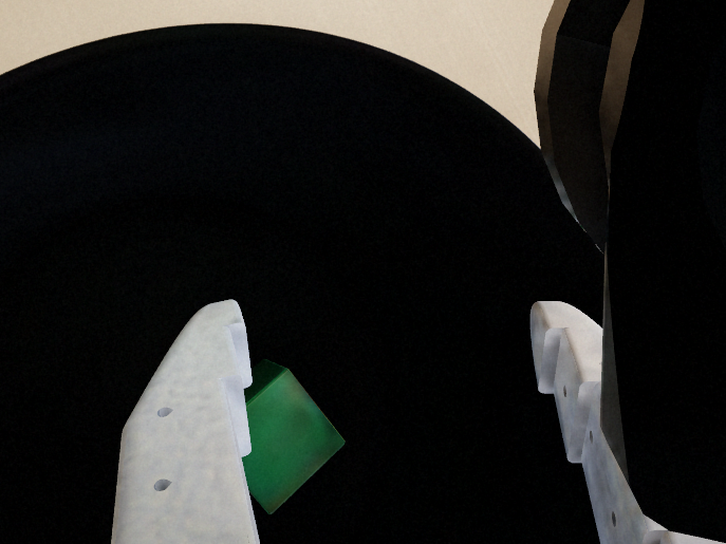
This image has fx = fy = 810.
[request] distance from fingertips to point (x=350, y=354)?
[reply] Approximately 79 mm
[request] Range to point (x=51, y=107)?
[reply] Approximately 108 mm
[request] How far forward, along the gripper's axis, is point (x=210, y=195) from the tips of the jaws?
[reply] Approximately 63 mm
[request] distance left right from fingers to point (x=210, y=195)?
[reply] Left: 43 mm
[request] Check: point (x=51, y=107) lies to the left of the end effector? (Y/N)
[reply] Y
